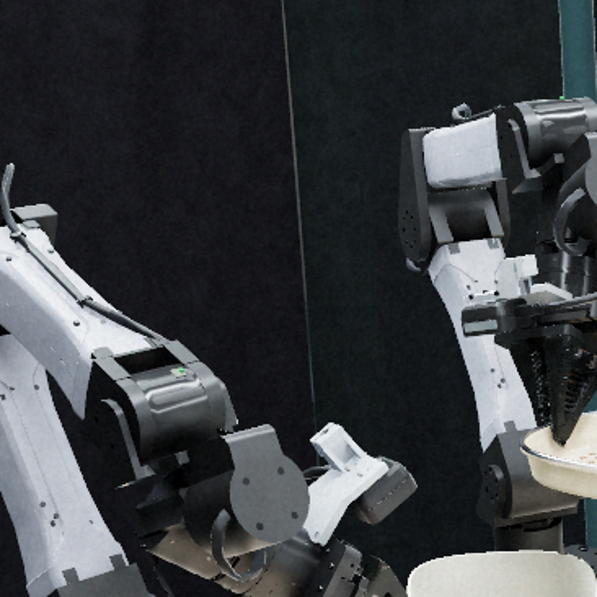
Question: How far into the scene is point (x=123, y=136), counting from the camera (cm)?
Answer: 295

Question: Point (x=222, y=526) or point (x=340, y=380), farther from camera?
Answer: point (x=340, y=380)

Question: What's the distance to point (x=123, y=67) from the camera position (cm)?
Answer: 293

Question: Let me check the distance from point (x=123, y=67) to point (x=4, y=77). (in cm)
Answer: 22

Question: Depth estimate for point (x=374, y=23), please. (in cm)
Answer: 312

